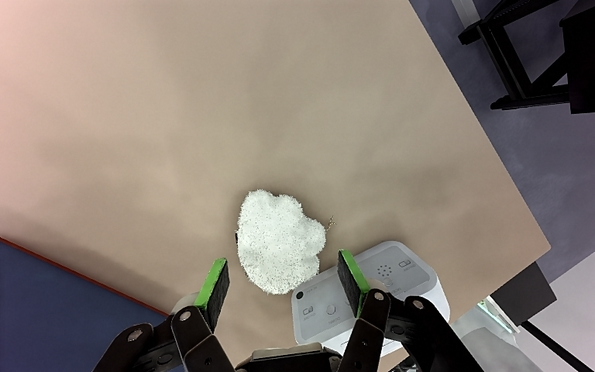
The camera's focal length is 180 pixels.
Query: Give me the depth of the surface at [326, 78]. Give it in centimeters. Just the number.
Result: 14.4
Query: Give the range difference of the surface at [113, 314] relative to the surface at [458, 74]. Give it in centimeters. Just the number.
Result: -85.1
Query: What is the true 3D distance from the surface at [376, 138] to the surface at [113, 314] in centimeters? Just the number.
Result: 29.5
